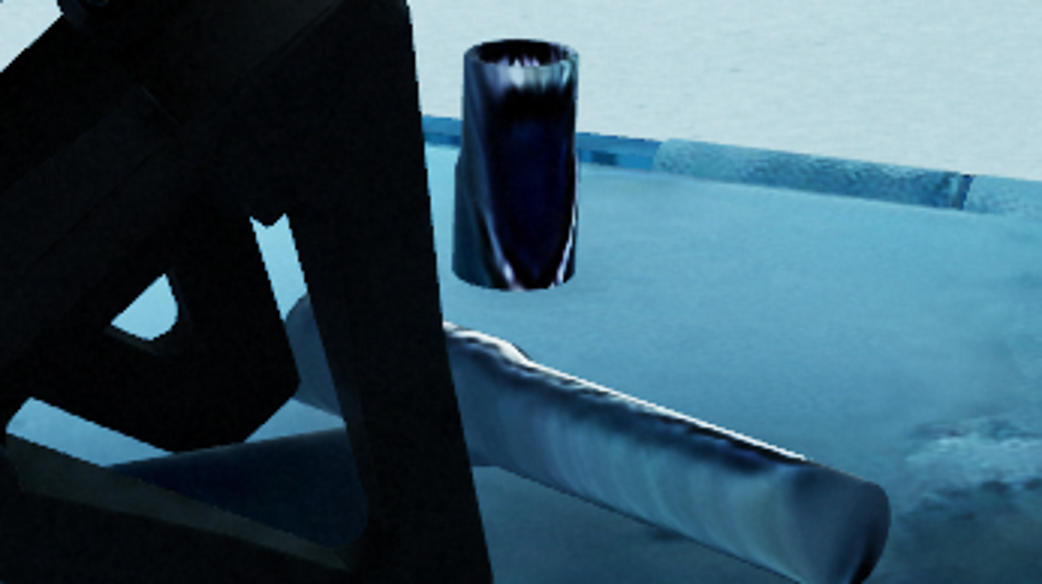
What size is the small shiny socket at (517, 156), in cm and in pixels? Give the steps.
Physical size ≈ 3.6 cm
Edge pixels: (511, 291), (523, 39)
Size in pixels = √((523 − 511)² + (291 − 39)²) = 252 px
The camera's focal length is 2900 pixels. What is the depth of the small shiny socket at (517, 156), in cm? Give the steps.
Distance = focal length × physical size ÷ size in pixels = 2900 × 3.6 ÷ 252 = 41.4 cm
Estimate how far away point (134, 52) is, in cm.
24.8
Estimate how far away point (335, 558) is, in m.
0.283
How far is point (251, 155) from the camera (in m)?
0.237
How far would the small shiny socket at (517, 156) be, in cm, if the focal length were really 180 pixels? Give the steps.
Distance = focal length × physical size ÷ size in pixels = 180 × 3.6 ÷ 252 = 2.6 cm
